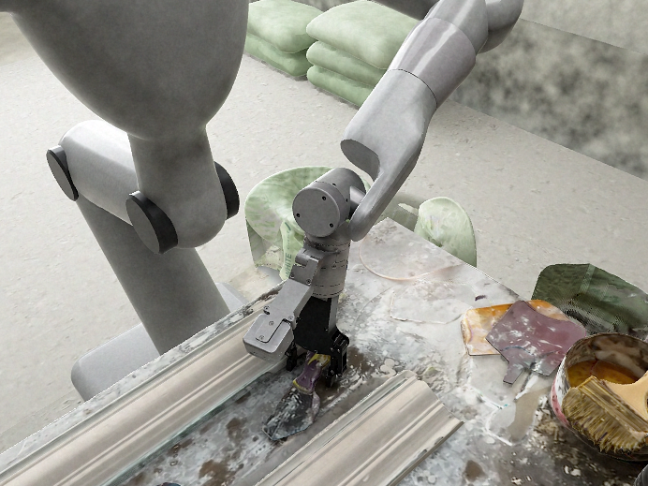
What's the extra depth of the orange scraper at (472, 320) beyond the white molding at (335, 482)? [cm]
21.1 centimeters
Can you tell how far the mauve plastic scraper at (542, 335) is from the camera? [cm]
80.5 centimeters
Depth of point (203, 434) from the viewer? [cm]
69.2 centimeters
